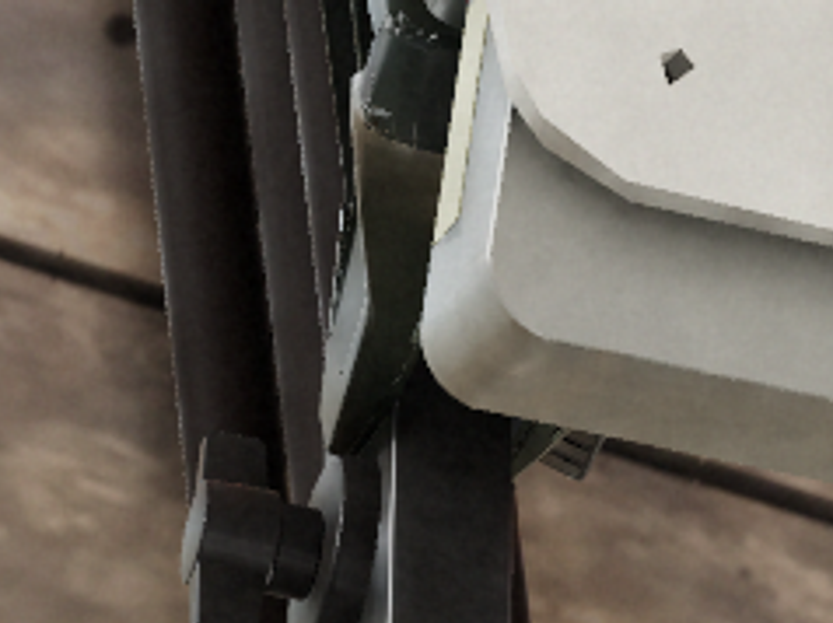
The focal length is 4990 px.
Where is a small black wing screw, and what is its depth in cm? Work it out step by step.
Position in the image: (232, 551)
Endpoints: (186, 532), (321, 557)
Size in pixels = √((321 − 186)² + (557 − 532)²) = 137 px
Actual size ≈ 1.5 cm
Distance = focal length × actual size / size in pixels = 4990 × 1.5 / 137 = 54.6 cm
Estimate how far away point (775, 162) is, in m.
0.38
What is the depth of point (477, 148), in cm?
38.5
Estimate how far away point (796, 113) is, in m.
0.38
